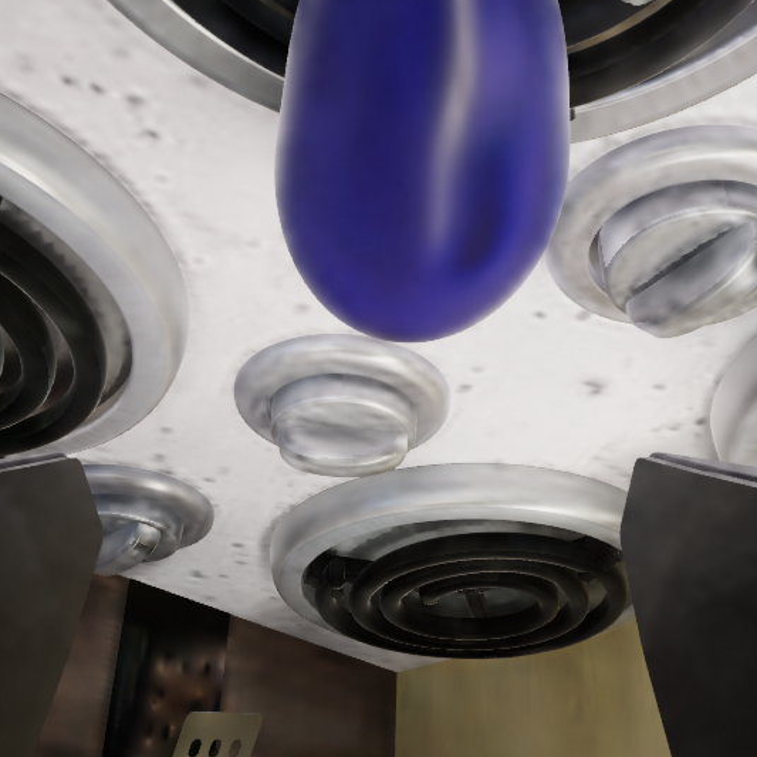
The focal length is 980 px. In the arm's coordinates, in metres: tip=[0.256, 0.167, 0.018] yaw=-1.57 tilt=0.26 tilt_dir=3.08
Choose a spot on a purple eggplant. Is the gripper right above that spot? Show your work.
Purple eggplant: pixel (388, 183)
Going straight down, the gripper lands at: (372, 220)
Error right in the picture ~ 0.002 m
Error up in the picture ~ 0.005 m
Picture right, in the arm's axes = (cos(yaw), sin(yaw)) = (cos(-1.57), sin(-1.57)) = (0.001, -1.000)
Picture up, in the arm's axes = (-sin(yaw), cos(yaw)) = (1.000, 0.001)
Move = error right * picture right + error up * picture up = 0.002 * (0.001, -1.000) + 0.005 * (1.000, 0.001) = (0.005, -0.002) m
Target = tip + move = (0.256, 0.167) + (0.005, -0.002) = (0.261, 0.165) m
Length of the move = sqrt(0.005**2 + (-0.002)**2) = 0.005 m
Lined up (within 0.02 m)? 0.005 < 0.02, so yes
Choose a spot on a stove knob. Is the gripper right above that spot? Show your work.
Stove knob: pixel (671, 254)
Going straight down, the gripper lands at: (372, 220)
Error right in the picture ~ 0.053 m
Error up in the picture ~ -0.056 m
Picture right, in the arm's axes = (cos(yaw), sin(yaw)) = (cos(-1.57), sin(-1.57)) = (0.001, -1.000)
Picture up, in the arm's axes = (-sin(yaw), cos(yaw)) = (1.000, 0.001)
Move = error right * picture right + error up * picture up = 0.053 * (0.001, -1.000) + (-0.056) * (1.000, 0.001) = (-0.056, -0.053) m
Target = tip + move = (0.256, 0.167) + (-0.056, -0.053) = (0.200, 0.114) m
Length of the move = sqrt((-0.056)**2 + (-0.053)**2) = 0.077 m
Lined up (within 0.02 m)? 0.077 >= 0.02, so no
